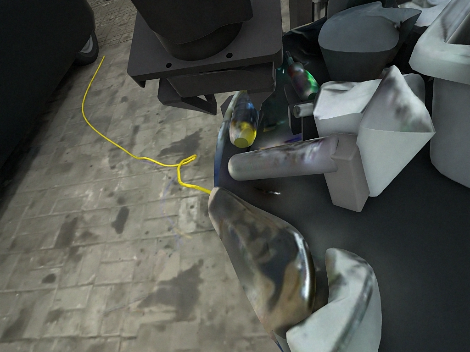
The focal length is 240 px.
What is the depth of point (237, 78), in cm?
16.1
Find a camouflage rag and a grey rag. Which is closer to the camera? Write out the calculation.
Camouflage rag: pixel (260, 265), depth ~ 17.1 cm
Grey rag: pixel (350, 30), depth ~ 25.4 cm
Depths: 17.1 < 25.4
Answer: camouflage rag
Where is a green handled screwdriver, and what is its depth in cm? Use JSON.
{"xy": [310, 87], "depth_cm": 26.1}
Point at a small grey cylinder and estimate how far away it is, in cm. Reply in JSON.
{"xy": [297, 111], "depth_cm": 22.1}
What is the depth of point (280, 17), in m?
0.14
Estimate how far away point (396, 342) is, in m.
0.15
